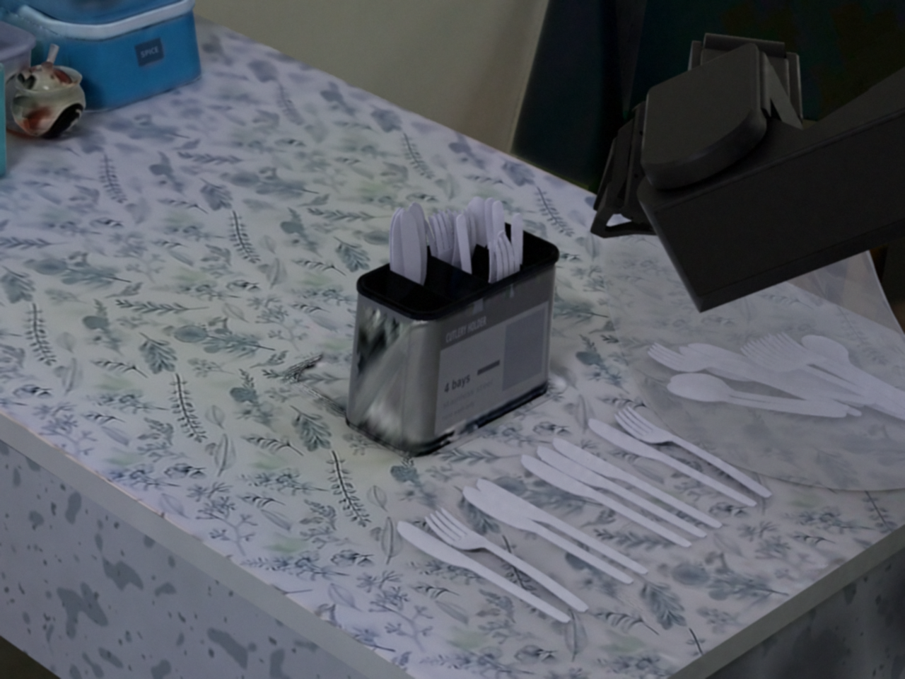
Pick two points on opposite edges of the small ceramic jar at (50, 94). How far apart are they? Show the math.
Physical size ≈ 8.2 cm
Opposite edges: (18, 125), (76, 71)
Apparent size = √((76 - 18)² + (125 - 71)²) = 79 px
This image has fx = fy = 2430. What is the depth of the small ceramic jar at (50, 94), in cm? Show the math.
Depth = focal length × physical size / apparent size = 2430 × 8.2 / 79 = 252.2 cm
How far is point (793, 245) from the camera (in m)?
1.474
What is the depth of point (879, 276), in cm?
367.8
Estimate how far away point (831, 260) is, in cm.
149.1
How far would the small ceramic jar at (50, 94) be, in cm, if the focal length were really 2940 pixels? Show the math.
Depth = focal length × physical size / apparent size = 2940 × 8.2 / 79 = 305.2 cm
